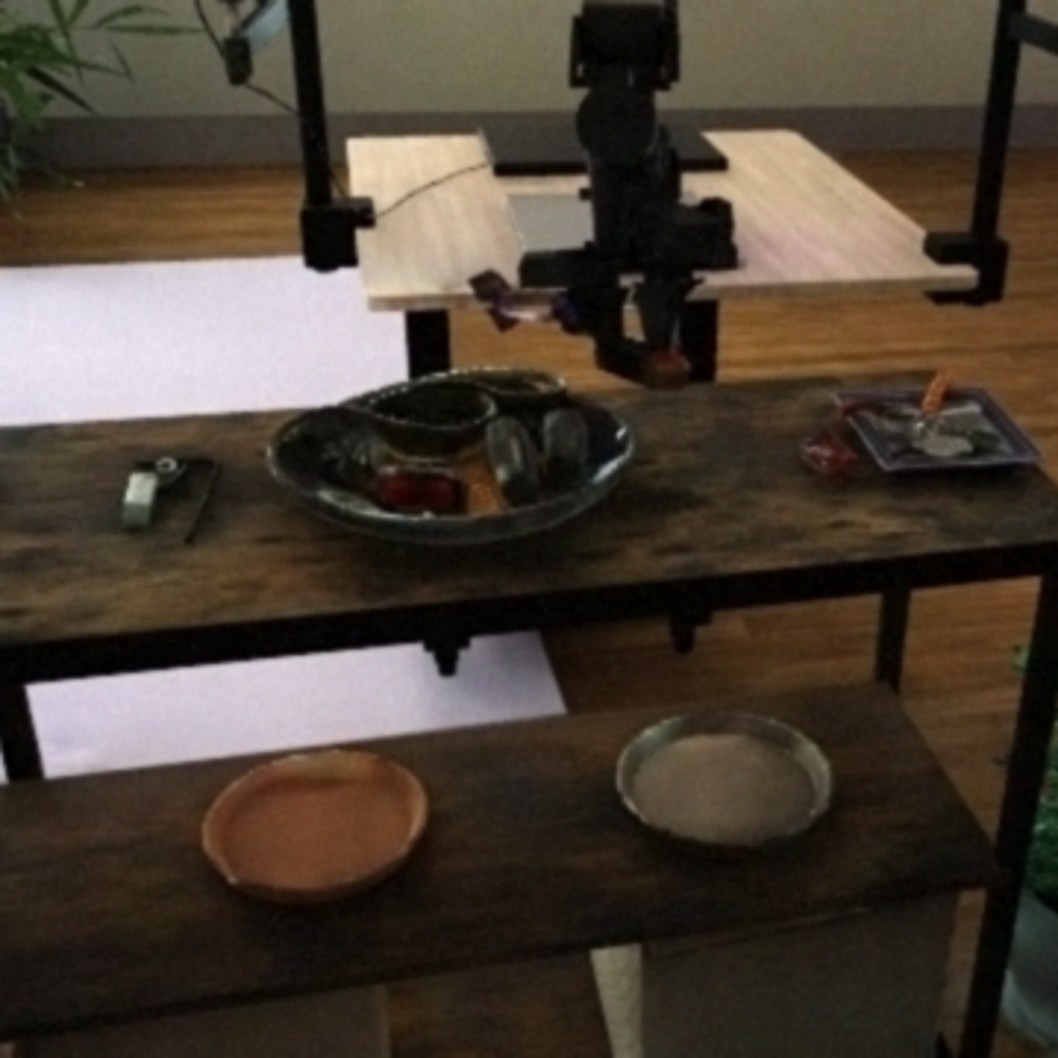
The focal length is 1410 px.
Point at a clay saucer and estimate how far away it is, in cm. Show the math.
Location: (327, 827)
Endpoints: (203, 841), (428, 813)
Apparent size = √((428 − 203)² + (841 − 813)²) = 227 px
True size ≈ 19.2 cm
Distance from the camera = focal length × true size / apparent size = 1410 × 19.2 / 227 = 119.3 cm
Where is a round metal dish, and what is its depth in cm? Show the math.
Location: (724, 786)
Endpoints: (617, 784), (833, 784)
Apparent size = 833 − 617 = 216 px
True size ≈ 20.3 cm
Distance from the camera = focal length × true size / apparent size = 1410 × 20.3 / 216 = 132.5 cm
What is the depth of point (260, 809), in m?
1.285
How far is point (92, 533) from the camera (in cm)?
103.2
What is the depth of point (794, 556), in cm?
103.8
